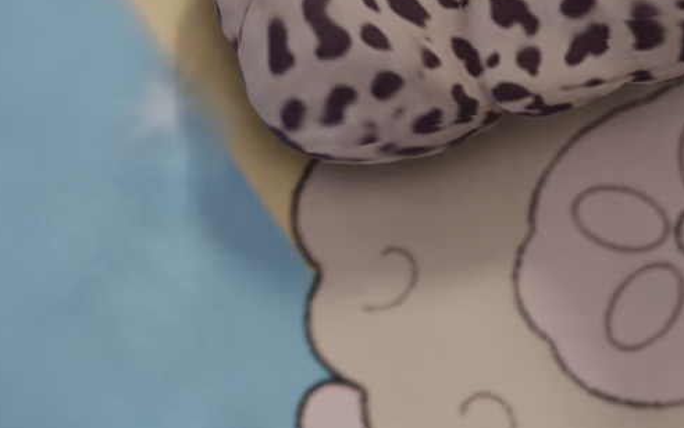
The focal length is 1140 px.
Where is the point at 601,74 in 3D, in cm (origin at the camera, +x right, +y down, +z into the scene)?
(3.8, -2.0, 16.6)

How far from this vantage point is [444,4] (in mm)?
170

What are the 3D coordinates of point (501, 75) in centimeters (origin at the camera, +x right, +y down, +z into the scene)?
(2.3, -2.0, 16.6)

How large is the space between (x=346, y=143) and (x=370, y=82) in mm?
13

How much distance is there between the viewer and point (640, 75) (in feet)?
0.546

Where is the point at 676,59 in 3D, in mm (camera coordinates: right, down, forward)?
(48, -22, 163)

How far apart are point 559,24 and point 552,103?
11mm

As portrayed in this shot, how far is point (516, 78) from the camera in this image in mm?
166

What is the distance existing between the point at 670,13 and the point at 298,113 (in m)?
0.056

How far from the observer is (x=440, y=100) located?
0.166 m

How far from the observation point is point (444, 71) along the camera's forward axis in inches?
6.48

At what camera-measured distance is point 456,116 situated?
16.9cm

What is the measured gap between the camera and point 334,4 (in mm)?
166

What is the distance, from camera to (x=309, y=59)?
0.549 feet

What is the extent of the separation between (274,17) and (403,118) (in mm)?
24

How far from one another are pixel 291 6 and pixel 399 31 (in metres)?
0.017

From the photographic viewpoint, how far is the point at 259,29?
17.2cm

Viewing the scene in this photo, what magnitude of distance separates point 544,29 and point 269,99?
0.139 ft
